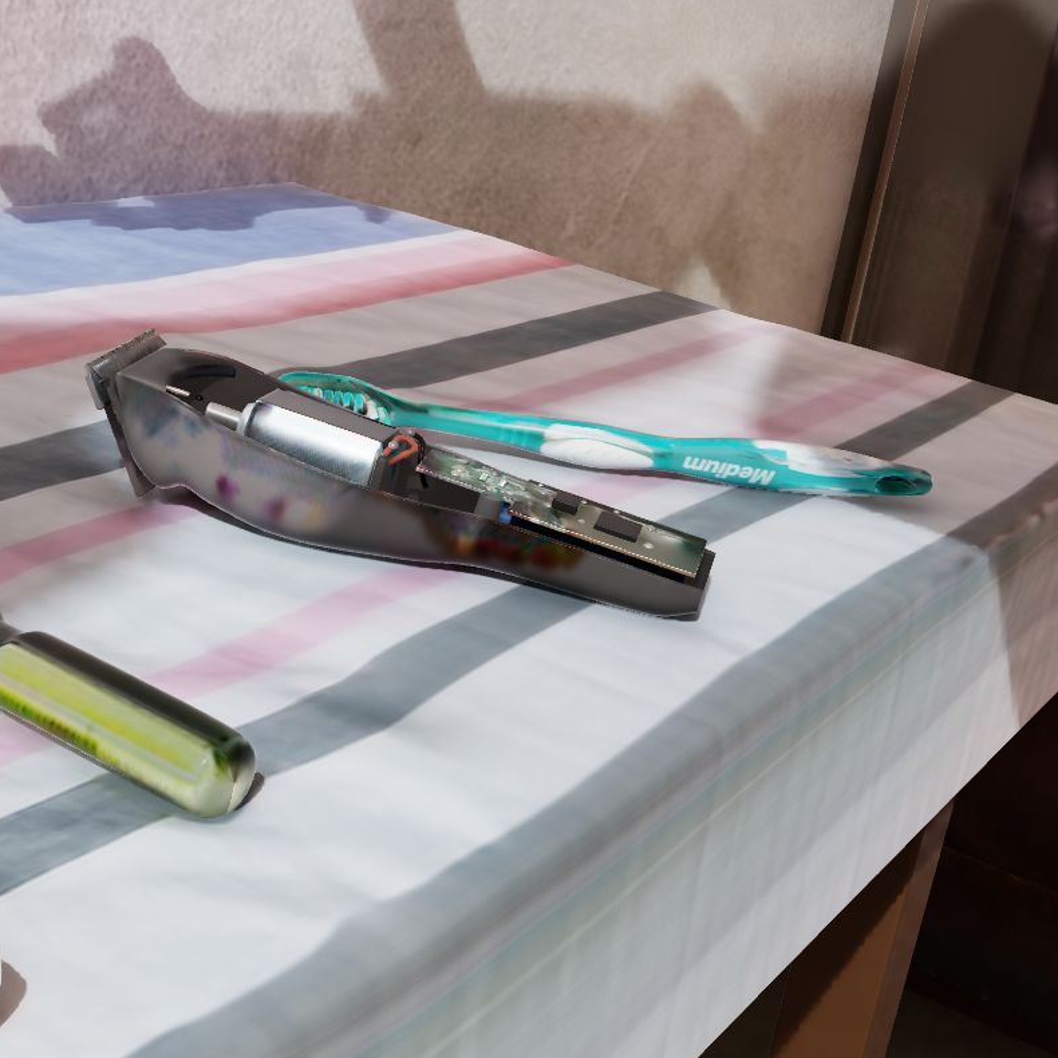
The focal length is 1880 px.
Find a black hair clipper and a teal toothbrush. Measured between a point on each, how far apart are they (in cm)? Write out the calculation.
Black hair clipper: pixel (160, 423), depth ≈ 41.8 cm
Teal toothbrush: pixel (760, 468), depth ≈ 51.2 cm
Gap in the image plane ≈ 14.4 cm
Depth gap = 51.2 − 41.8 = 9.4 cm
Distance = √(gap in the image plane² + depth gap²) = √(14.4² + 9.4²) = 17.2 cm
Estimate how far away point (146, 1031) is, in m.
0.250
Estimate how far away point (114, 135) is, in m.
0.724
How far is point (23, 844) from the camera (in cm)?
28.5
